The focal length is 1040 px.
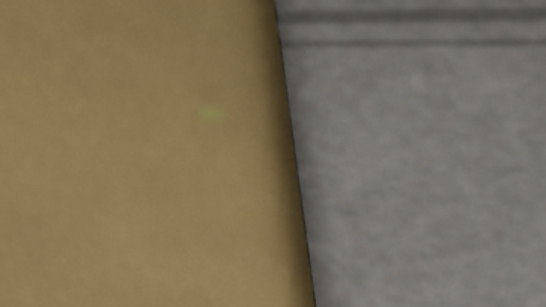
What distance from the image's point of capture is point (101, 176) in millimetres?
187

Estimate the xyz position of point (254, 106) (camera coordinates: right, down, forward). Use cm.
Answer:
(-0.3, -0.8, 17.1)

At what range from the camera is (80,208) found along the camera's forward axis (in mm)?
192

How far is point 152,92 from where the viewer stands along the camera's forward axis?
17.6 centimetres

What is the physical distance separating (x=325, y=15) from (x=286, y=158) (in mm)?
29

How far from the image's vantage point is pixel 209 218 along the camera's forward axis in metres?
0.183

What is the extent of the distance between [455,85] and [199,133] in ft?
0.152

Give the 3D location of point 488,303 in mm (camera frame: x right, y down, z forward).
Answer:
(35, 24, 166)

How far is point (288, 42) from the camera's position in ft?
0.518

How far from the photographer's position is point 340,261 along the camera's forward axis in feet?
0.564

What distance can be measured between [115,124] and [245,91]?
26 millimetres

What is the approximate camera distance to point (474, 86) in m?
0.151

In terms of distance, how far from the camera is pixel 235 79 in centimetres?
17.0

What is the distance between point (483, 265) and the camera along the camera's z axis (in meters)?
0.163

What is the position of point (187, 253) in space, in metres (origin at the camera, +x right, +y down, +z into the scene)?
(-0.015, 0.018, 0.188)
